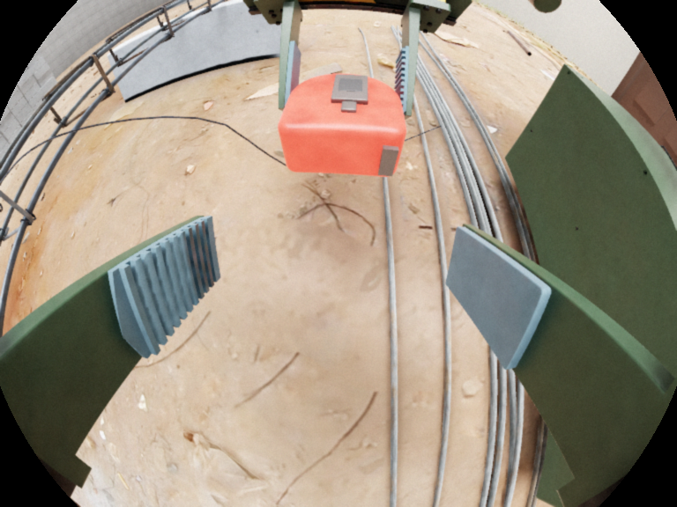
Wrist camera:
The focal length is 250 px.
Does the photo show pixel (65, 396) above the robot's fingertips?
No.
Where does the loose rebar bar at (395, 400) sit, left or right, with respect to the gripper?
Right.
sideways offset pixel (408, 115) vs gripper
Right 4.3 centimeters.
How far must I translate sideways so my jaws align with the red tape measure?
Left 0.6 centimeters.
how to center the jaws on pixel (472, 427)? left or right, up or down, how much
Right 16.8 centimeters, down 25.4 centimeters.
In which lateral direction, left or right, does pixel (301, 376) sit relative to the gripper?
Left.
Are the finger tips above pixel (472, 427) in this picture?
Yes.
